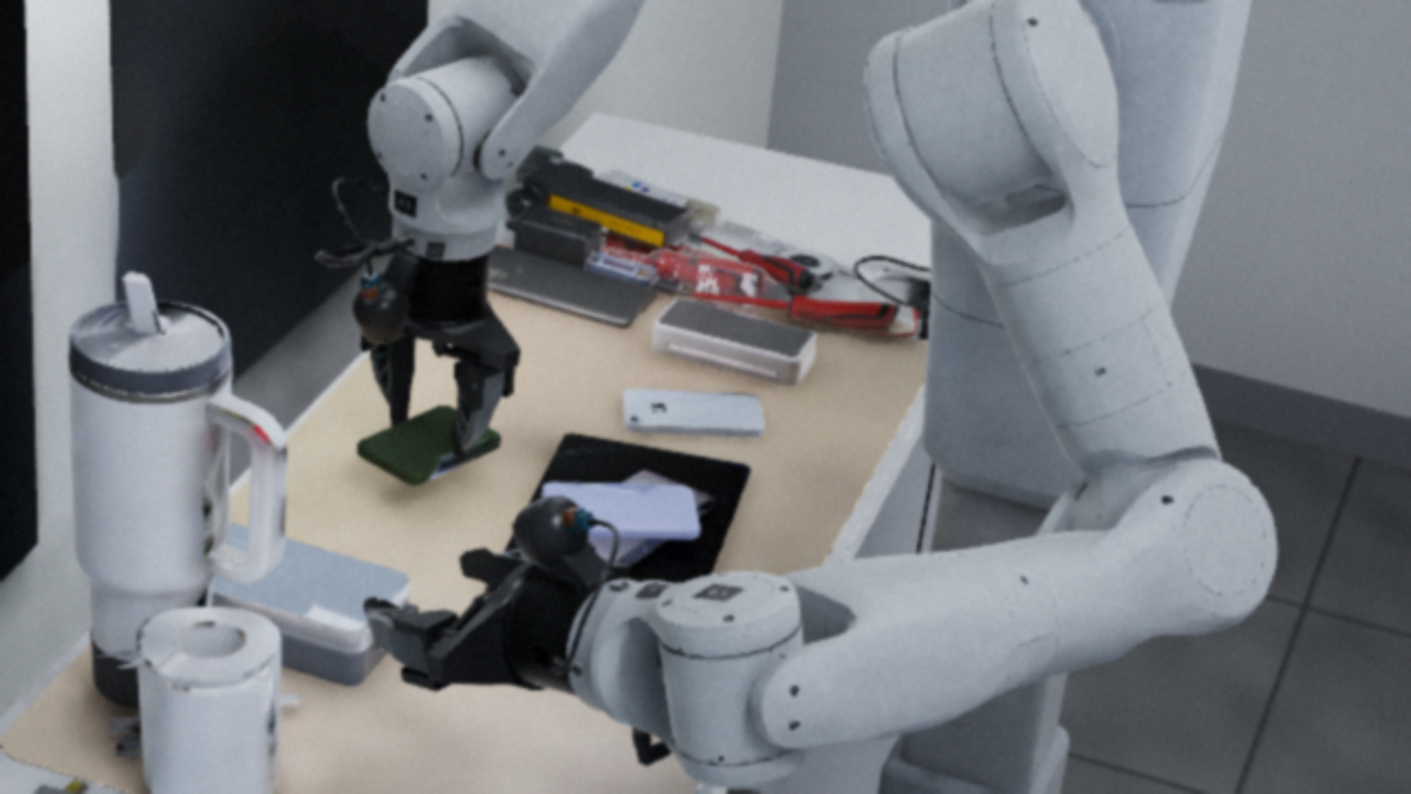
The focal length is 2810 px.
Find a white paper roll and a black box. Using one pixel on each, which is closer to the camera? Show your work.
White paper roll: pixel (212, 709), depth ~ 171.4 cm
Black box: pixel (642, 210), depth ~ 248.5 cm
Compare the depths: 171.4 < 248.5
Closer to the camera: white paper roll
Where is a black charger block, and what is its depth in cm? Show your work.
Pixel: (585, 239)
Opposite edges: (507, 221), (599, 246)
Size in the image = sqrt((599 - 507)**2 + (246 - 221)**2) = 95 px
True size ~ 8.7 cm
Depth = focal length * true size / size in the image = 2810 * 8.7 / 95 = 257.3 cm
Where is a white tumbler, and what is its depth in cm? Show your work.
Pixel: (122, 444)
Opposite edges: (74, 531), (284, 525)
Size in the image = sqrt((284 - 74)**2 + (531 - 525)**2) = 210 px
True size ~ 13.8 cm
Depth = focal length * true size / size in the image = 2810 * 13.8 / 210 = 184.7 cm
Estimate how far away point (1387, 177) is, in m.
3.70
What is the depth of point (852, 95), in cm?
392.5
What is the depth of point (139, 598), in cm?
179.8
